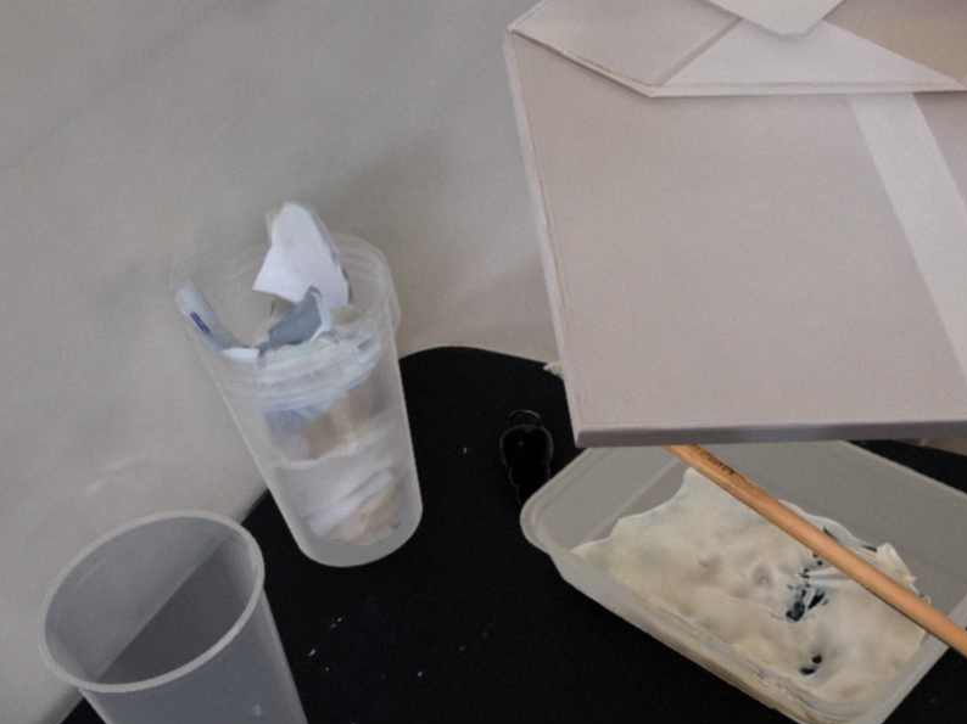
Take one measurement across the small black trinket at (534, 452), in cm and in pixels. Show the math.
Real size: about 2.4 cm
Opposite edges: (505, 463), (552, 446)
Size in pixels = sqrt((552 - 505)^2 + (463 - 446)^2) = 50 px
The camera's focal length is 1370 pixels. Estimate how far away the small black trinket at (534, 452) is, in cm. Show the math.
Depth = focal length * real size / size in pixels = 1370 * 2.4 / 50 = 65.8 cm
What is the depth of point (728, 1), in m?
0.43
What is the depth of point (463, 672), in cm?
57.1
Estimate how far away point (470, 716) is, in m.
0.55
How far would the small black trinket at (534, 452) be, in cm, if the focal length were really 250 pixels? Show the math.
Depth = focal length * real size / size in pixels = 250 * 2.4 / 50 = 12.0 cm
